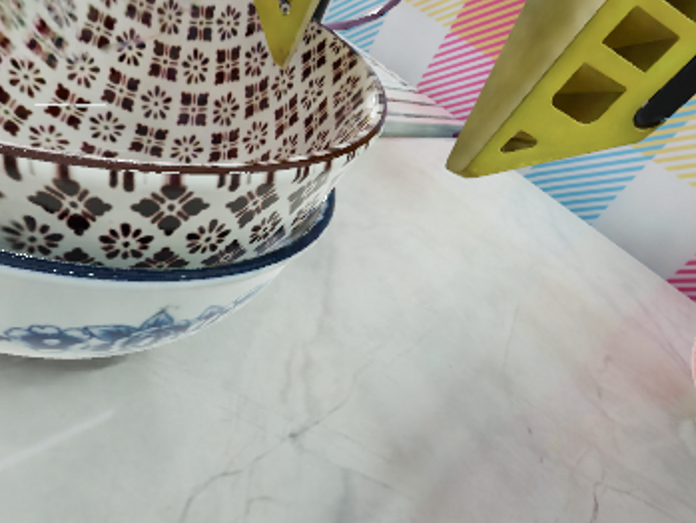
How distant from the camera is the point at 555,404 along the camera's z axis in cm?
20.7

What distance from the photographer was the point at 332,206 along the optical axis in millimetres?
114

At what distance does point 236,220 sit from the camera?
0.247 feet

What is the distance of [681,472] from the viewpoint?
0.213m

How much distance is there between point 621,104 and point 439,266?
0.541ft

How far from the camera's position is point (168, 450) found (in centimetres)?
11.5

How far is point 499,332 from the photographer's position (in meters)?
0.231

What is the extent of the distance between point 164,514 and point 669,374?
11.48 inches

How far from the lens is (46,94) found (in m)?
0.133

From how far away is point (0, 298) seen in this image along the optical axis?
0.068 m

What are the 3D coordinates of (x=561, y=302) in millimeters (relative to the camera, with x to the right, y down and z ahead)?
(129, 24, 293)

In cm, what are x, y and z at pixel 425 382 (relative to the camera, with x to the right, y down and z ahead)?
(2.8, 4.4, 17.8)

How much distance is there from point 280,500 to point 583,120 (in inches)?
4.37

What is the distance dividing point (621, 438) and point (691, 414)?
0.264ft

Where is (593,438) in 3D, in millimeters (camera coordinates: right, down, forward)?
(101, 72, 202)

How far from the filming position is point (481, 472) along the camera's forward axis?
0.158 m

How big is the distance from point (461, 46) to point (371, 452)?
53.1cm
